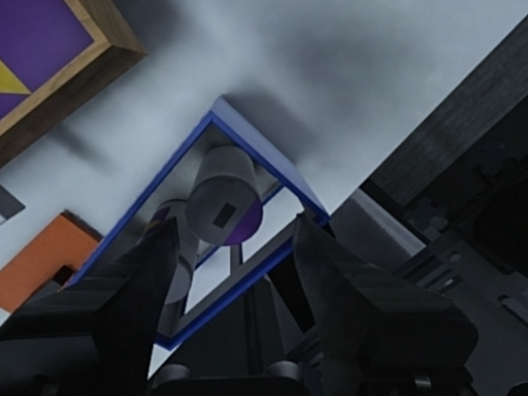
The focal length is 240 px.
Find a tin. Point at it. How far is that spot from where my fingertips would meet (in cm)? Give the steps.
Where the fingertips would meet: pixel (235, 232), depth ≈ 12.1 cm
Tin: pixel (219, 205), depth ≈ 13.2 cm
Ahead = object depth - fingertip depth = 13.2 - 12.1 = 1.1 cm
Right of the fingertips ≈ -0.9 cm
Down from the fingertips ≈ -1.2 cm
Straight-line distance = √(ahead² + right² + down²) = √(1.1² + (-0.9)² + (-1.2)²) = 1.9 cm
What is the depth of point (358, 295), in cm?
6.0
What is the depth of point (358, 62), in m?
0.176
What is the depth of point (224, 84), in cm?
18.0
